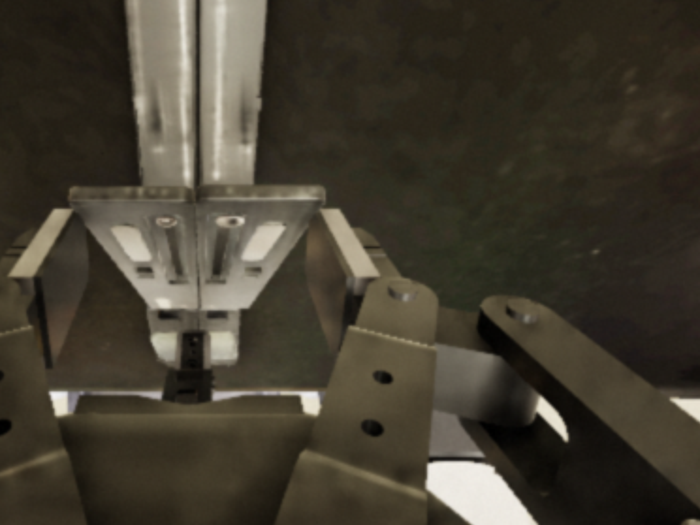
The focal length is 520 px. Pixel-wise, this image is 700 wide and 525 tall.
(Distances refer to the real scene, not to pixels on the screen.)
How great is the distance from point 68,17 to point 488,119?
0.691ft

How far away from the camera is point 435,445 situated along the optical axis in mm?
531

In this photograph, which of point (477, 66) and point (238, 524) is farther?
point (477, 66)

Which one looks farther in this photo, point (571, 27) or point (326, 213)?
point (571, 27)

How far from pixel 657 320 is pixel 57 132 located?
1.359 feet

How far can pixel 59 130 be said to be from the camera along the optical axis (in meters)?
0.23

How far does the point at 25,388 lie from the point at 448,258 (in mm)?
308

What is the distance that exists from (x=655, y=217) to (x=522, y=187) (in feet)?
0.29

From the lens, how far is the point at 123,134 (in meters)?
0.24

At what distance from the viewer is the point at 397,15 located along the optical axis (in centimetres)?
23.1

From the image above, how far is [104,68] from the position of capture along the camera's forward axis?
0.689 feet

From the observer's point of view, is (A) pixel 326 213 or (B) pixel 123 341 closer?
(A) pixel 326 213

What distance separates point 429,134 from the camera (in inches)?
11.06

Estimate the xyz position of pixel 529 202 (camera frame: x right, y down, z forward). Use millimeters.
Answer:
(95, -38, 330)

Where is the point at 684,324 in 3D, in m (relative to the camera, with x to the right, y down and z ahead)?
(0.216, 0.035, 0.444)

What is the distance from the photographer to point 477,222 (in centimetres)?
33.3

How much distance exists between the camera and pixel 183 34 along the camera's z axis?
0.20 m
